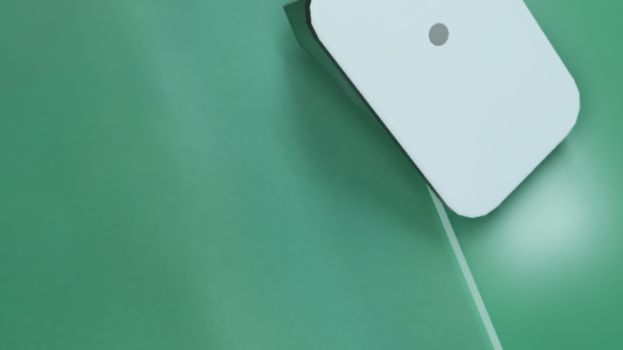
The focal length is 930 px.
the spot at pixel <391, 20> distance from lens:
203 millimetres
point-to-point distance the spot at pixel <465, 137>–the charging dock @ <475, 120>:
5 millimetres
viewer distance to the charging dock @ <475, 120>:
216 millimetres
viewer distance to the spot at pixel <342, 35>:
199 millimetres
